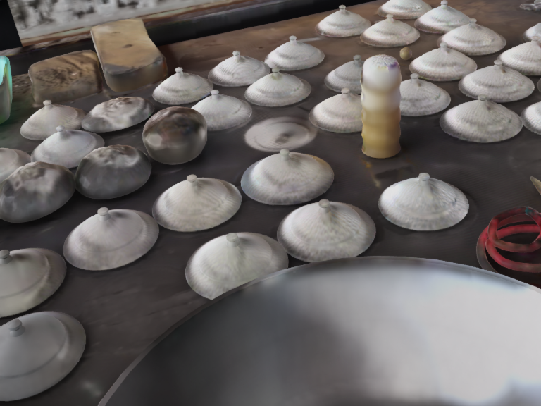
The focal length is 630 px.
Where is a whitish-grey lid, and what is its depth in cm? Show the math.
Pixel: (344, 239)
Opposite edges: (277, 236), (374, 223)
Size in the image = √((374 − 277)² + (236 − 223)²) = 98 px
Actual size ≈ 3.0 cm
Distance from the camera = focal length × actual size / size in the image = 630 × 3.0 / 98 = 19.3 cm
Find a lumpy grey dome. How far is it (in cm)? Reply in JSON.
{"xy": [33, 192], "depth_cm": 21.4}
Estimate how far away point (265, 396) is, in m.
0.142
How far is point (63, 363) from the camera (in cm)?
16.0
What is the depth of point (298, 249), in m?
0.188
